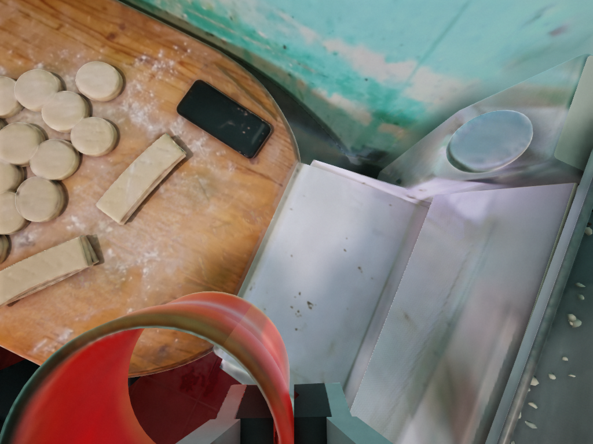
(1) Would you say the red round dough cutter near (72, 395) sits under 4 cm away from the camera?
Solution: no
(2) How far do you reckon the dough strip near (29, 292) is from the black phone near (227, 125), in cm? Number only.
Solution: 42.1
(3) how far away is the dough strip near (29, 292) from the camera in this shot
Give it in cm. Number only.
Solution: 38.3
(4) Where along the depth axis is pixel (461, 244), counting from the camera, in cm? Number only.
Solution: 25.5
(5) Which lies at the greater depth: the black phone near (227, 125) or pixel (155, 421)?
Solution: pixel (155, 421)
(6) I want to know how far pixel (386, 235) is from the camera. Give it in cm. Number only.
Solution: 37.1
